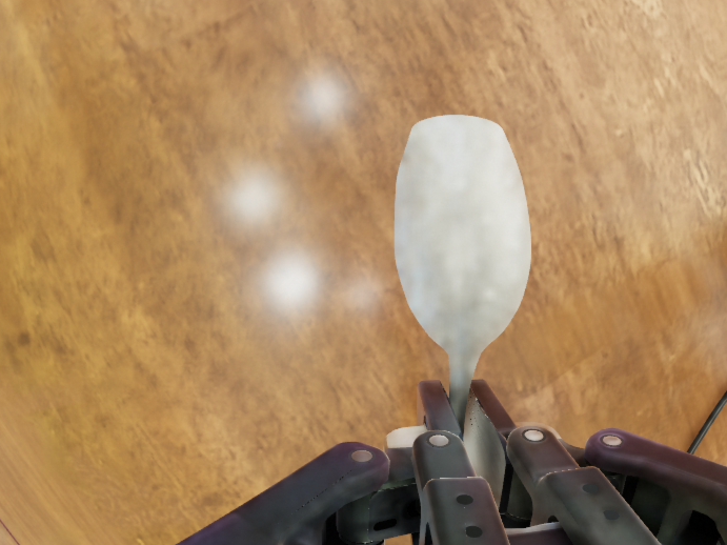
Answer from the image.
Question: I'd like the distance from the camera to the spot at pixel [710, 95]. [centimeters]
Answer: 19.9cm.

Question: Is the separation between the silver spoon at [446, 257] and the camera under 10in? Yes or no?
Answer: Yes.

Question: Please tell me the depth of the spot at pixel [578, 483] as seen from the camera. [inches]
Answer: 3.6in.

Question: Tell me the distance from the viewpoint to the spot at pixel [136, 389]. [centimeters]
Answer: 21.7cm.

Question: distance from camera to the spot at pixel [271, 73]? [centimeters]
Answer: 19.5cm.

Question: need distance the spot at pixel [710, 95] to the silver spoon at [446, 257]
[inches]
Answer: 6.6in.

